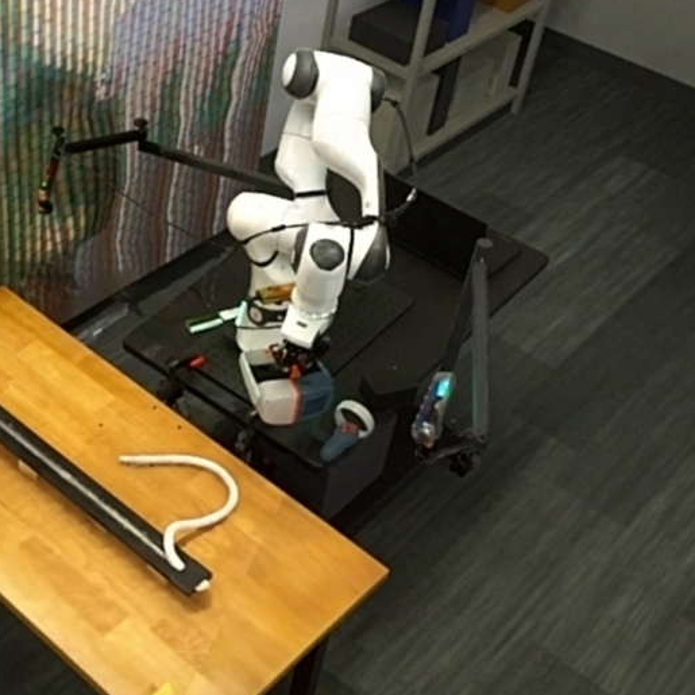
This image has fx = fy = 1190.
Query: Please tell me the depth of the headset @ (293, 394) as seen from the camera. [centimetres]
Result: About 244 cm.
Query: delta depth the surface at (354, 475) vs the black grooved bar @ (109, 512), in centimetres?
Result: About 45 cm.
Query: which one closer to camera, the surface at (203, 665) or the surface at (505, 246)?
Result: The surface at (203, 665).
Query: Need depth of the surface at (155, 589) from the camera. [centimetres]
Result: About 228 cm.
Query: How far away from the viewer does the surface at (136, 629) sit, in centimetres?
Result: About 221 cm.
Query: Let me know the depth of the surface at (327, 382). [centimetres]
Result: About 249 cm.
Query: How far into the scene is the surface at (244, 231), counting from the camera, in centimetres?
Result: About 257 cm.
